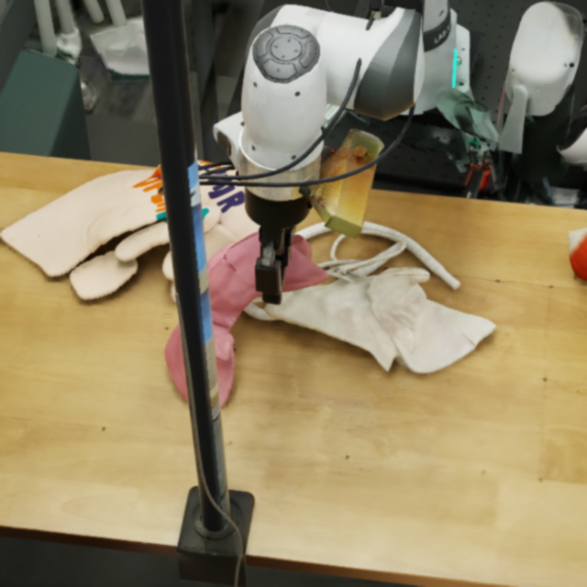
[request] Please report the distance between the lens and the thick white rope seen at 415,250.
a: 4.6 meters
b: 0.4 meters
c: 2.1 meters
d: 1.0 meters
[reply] c
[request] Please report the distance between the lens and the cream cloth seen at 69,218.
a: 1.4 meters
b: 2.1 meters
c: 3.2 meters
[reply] b
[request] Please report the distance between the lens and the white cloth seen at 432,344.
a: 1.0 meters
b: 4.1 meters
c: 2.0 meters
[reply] c
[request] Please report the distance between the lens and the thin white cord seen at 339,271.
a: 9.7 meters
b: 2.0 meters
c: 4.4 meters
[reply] b
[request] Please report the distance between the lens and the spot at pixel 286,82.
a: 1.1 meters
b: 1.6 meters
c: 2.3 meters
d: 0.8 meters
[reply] b
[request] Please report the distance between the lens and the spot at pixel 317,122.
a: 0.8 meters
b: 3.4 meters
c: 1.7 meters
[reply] c
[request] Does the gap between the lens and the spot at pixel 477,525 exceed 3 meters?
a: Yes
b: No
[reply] b
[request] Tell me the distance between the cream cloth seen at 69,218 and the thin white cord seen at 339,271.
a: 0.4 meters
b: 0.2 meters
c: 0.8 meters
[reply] a
